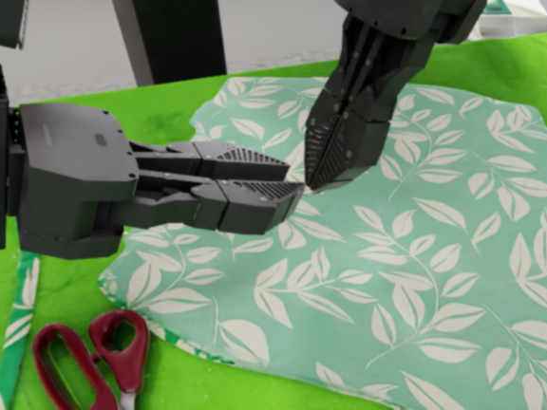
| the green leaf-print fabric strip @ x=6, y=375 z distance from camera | 32.8 cm |
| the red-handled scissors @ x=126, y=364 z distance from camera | 32.1 cm |
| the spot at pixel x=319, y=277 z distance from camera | 37.4 cm |
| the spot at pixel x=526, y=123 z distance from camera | 50.2 cm |
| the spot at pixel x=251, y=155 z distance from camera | 34.5 cm |
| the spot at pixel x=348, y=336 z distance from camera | 33.8 cm |
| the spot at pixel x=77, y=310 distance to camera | 36.5 cm |
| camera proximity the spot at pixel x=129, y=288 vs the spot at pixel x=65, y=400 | The spot at pixel x=65, y=400 |
